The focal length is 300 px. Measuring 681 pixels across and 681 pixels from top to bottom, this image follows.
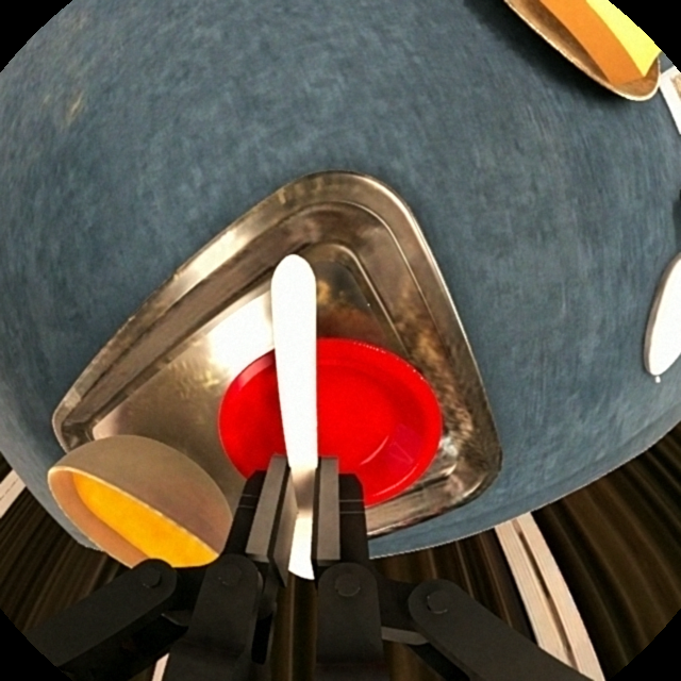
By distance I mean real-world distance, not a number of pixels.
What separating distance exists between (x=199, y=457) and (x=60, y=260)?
0.451 ft

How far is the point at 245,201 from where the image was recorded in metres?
0.102

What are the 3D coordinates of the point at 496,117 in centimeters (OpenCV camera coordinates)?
(6.4, -9.2, 8.7)

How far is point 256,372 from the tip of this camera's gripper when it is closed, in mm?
46

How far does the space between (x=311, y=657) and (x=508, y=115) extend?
498 mm

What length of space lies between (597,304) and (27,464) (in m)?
0.521

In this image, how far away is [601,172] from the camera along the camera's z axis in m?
0.090

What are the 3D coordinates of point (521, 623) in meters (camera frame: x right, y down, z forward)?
(0.180, 0.280, 0.159)

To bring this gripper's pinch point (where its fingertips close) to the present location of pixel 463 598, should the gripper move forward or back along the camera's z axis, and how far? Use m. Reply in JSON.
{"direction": "back", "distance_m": 0.044}

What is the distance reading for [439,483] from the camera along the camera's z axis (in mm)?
154

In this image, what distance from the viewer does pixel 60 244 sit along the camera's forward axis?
0.103 metres

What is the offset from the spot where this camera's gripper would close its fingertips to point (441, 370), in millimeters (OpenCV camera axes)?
(52, -34, 33)

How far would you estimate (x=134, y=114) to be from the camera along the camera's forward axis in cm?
8.3

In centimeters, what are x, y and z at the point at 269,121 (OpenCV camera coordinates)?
(-2.7, -8.3, 9.0)

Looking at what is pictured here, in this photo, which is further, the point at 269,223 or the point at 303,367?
the point at 269,223

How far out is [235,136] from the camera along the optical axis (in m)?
0.092

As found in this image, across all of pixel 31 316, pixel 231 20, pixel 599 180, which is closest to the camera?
pixel 231 20

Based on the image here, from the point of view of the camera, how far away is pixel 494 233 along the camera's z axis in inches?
4.19

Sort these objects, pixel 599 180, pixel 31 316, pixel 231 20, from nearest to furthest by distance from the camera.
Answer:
1. pixel 231 20
2. pixel 599 180
3. pixel 31 316

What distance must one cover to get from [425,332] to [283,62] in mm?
123

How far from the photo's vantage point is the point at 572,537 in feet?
0.704

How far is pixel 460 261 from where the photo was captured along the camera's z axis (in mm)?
111

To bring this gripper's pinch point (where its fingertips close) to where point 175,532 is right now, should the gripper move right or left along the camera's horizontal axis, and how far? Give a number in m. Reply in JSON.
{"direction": "left", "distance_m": 0.078}

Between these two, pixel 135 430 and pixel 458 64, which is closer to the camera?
pixel 458 64

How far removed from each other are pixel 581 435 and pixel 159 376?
263 millimetres

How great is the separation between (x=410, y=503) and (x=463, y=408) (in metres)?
0.076

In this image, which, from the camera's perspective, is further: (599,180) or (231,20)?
(599,180)
